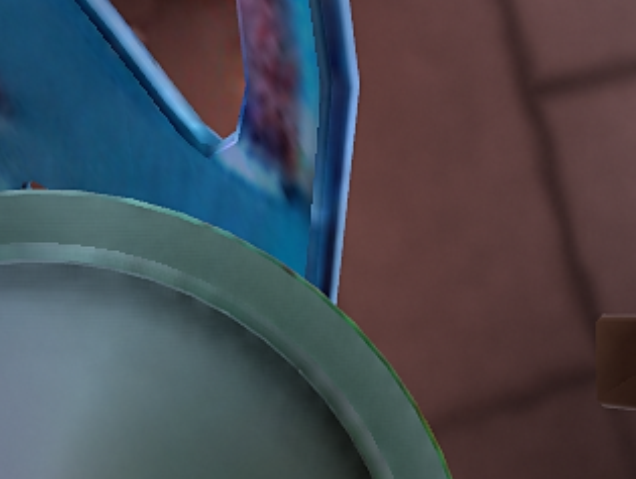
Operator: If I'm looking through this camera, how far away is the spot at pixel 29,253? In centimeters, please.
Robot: 13.7
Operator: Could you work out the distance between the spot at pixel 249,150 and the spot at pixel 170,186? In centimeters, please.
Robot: 3.0
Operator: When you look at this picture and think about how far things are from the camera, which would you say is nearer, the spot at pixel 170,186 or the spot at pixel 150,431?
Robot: spot at pixel 150,431
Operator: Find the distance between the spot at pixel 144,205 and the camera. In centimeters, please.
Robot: 14.2
